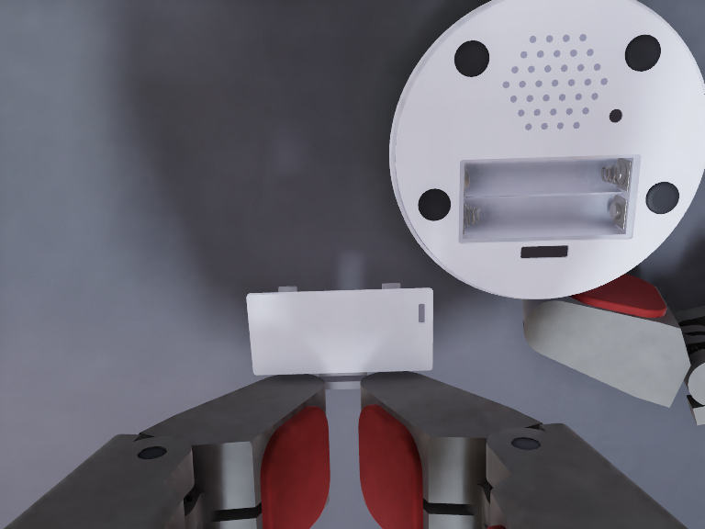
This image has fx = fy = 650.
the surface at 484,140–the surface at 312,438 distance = 3.6 inches
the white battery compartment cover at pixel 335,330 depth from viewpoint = 7.0 inches
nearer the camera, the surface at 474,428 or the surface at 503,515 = the surface at 503,515
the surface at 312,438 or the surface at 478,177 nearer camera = the surface at 312,438
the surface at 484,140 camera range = 7.1 inches
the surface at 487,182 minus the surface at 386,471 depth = 1.5 inches
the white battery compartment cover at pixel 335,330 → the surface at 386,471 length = 1.6 inches
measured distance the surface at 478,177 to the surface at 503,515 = 4.4 inches
